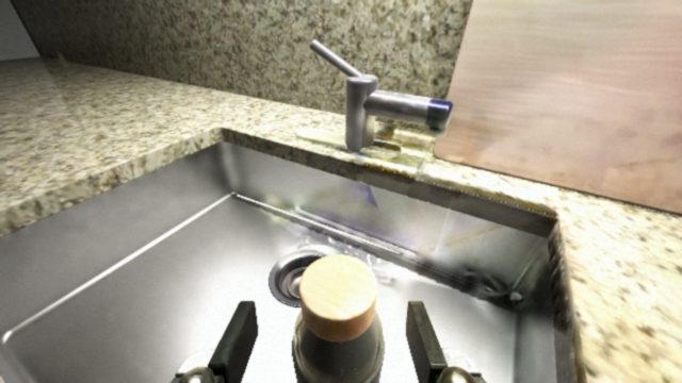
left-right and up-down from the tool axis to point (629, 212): Right by 13.4 inches / down by 0.7 inches
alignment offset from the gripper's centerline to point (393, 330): Right by 3.0 inches / down by 7.6 inches
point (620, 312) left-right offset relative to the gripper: Right by 8.8 inches
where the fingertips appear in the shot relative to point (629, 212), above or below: Below
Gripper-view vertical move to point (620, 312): Down
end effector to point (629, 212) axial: 6.9 inches
